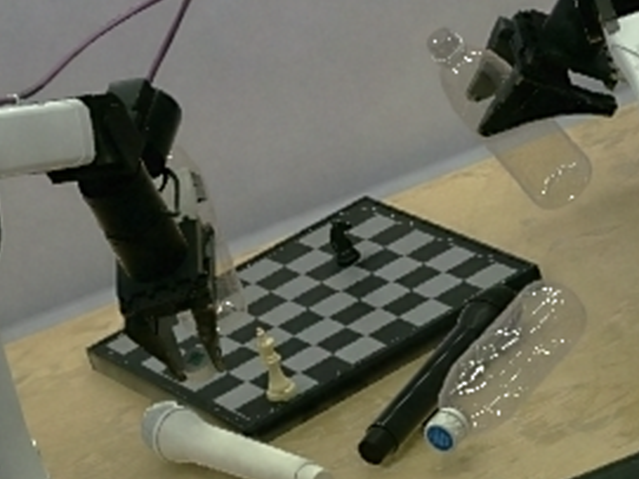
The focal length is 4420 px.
In the real scene, the spot at pixel 387,369 and the white microphone at 291,473 are separated by 0.21 metres, point to point.
By my estimate, the white microphone at 291,473 is 3.67 metres from the camera.
The depth at the spot at pixel 187,411 is 3.81 metres.
